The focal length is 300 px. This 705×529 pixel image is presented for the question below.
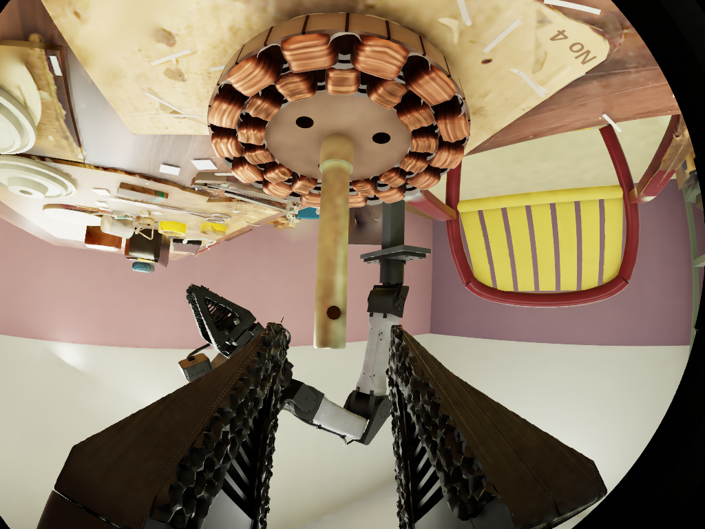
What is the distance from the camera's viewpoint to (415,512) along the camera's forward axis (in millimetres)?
61

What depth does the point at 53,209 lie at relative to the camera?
0.291 metres

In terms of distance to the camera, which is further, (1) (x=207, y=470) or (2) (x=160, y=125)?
(2) (x=160, y=125)

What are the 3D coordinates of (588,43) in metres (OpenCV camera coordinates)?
(0.100, -0.094, 0.072)

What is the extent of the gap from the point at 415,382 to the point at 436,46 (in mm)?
129

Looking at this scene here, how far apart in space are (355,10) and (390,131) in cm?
6.0

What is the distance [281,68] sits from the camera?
9.8cm

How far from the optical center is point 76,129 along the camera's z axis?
0.139 metres

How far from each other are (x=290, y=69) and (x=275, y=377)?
4.35 inches

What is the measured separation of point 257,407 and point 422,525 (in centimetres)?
5.1

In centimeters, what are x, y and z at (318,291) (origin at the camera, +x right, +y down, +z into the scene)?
(-1.4, 1.1, 11.8)

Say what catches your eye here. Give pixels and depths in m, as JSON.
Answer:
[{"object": "board", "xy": [54, 135], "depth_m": 0.133}, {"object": "metal bearing puller", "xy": [203, 180], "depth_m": 0.251}, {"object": "armchair", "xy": [664, 156], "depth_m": 0.248}, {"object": "copper wound motor core", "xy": [343, 109], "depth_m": 0.119}]

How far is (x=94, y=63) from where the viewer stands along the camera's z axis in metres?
0.086

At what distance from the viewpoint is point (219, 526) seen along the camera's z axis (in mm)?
38

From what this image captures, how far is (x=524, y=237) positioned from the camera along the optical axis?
676 mm

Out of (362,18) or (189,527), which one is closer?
(189,527)

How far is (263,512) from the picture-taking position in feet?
0.199

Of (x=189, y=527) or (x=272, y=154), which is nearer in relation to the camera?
(x=189, y=527)
